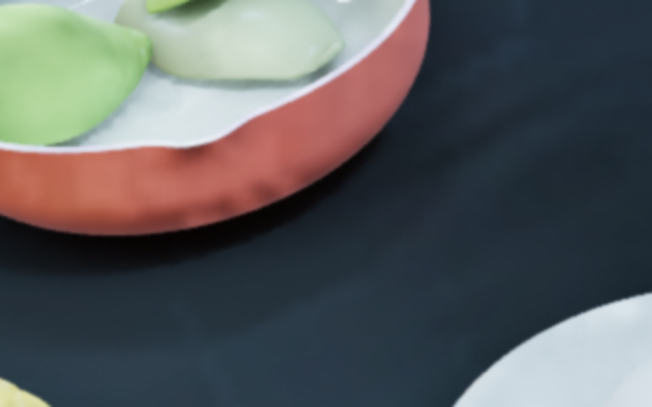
depth of the green vegetable at pixel [43, 51]
35.1 centimeters.
I want to know how far the surface at [620, 103] is from the green vegetable at pixel [43, 51].
12.3 centimeters.
From the camera, how far is the surface at [6, 14]?
35.5 centimeters.
What is the direct line distance between the surface at [456, 384] and the surface at [6, 14]?
13.6 centimeters.
Tell which is farther away: the surface at [620, 103] or the surface at [531, 328].
The surface at [620, 103].
What's the camera's distance to the surface at [620, 238]?
31.1 centimeters.
How far are the surface at [620, 238] and the surface at [120, 379] from each other?
9.7 centimeters.
